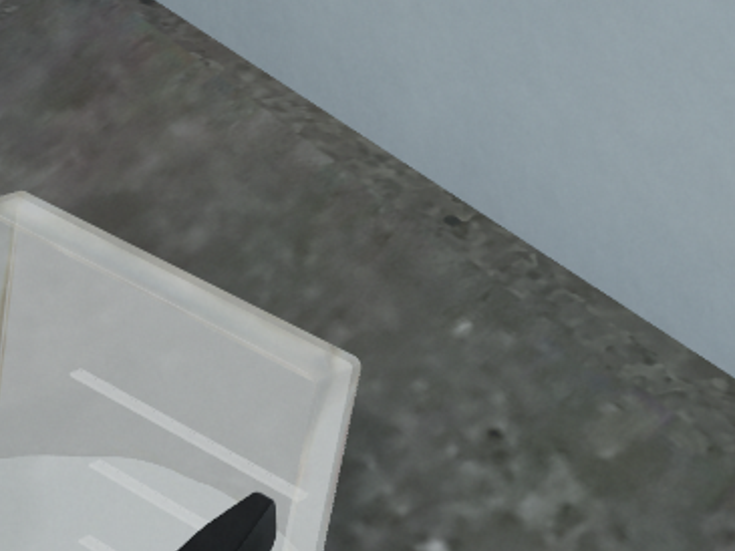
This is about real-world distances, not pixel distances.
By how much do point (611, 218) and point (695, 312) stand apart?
0.040 metres

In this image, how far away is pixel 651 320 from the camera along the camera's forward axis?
0.595 meters

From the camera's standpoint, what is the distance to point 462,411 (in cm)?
55.1

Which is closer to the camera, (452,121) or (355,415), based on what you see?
(355,415)

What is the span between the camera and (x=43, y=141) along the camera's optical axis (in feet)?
2.157

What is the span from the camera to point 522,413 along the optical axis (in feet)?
1.813

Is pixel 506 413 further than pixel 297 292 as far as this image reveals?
No

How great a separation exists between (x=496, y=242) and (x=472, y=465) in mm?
115

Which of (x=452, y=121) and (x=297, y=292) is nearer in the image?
(x=297, y=292)

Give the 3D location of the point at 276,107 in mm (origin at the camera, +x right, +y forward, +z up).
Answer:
(-32, 690, 60)

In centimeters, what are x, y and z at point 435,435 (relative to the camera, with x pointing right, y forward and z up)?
(1.9, 54.1, -4.5)

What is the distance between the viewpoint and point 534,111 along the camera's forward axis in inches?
23.83

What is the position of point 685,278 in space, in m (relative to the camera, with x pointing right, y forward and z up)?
(0.095, 0.578, -0.001)

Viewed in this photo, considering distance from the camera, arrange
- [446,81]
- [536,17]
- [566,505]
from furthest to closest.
1. [446,81]
2. [536,17]
3. [566,505]

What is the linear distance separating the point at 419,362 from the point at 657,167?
3.57 inches

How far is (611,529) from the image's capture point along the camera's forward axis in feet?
1.685

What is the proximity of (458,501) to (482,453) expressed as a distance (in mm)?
23

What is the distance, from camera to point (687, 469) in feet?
1.763

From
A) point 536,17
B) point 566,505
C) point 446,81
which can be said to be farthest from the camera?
point 446,81

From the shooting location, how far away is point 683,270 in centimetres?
57.7

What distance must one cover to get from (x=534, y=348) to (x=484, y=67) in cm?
9.7

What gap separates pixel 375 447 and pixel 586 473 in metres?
0.059

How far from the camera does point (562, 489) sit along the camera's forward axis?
526 mm
